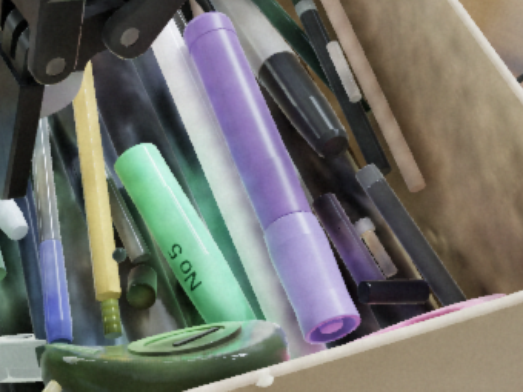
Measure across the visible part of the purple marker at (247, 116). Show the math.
Physical size ≈ 1.6 cm
Edges: (219, 128), (267, 109)
Size in pixels = √((267 - 219)² + (128 - 109)²) = 52 px
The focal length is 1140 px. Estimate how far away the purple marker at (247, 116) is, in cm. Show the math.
Depth = focal length × physical size / size in pixels = 1140 × 1.6 / 52 = 35.1 cm
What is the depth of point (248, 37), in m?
0.403
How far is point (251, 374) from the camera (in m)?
0.260
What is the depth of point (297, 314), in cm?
32.9
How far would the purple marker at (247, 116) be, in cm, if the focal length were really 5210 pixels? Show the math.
Depth = focal length × physical size / size in pixels = 5210 × 1.6 / 52 = 160.3 cm
